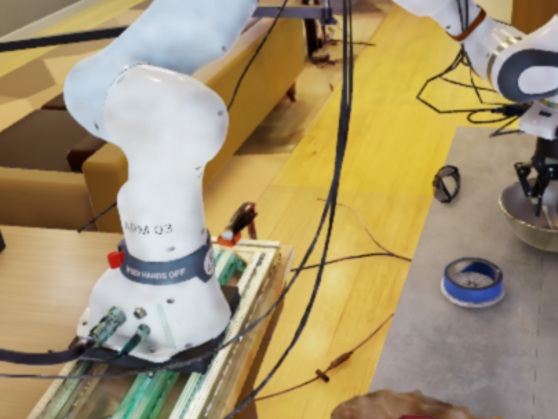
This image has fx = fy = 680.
To grasp the blue tape @ (477, 266), the gripper must open about 0.1 m.
Of the black sunglasses @ (451, 170) and the blue tape @ (477, 266), the lower depth value goes to the blue tape.
